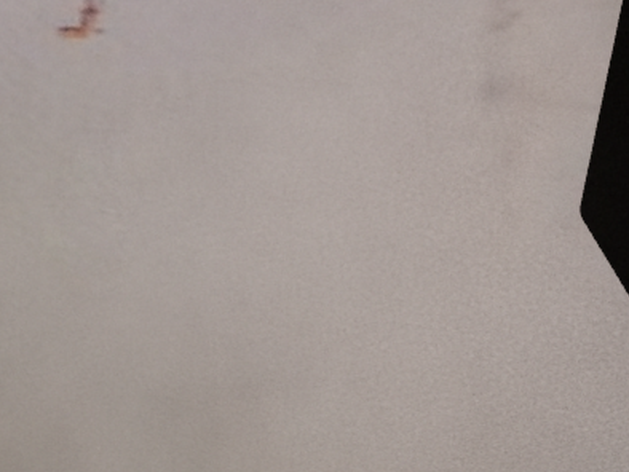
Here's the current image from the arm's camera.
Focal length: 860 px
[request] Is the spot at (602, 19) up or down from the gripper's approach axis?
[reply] down
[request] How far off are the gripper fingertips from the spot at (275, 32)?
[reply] 11 centimetres
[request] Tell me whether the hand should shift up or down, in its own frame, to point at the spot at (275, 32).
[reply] down
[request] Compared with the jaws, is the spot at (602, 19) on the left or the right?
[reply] right
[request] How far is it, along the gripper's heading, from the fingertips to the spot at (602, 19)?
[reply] 10 centimetres
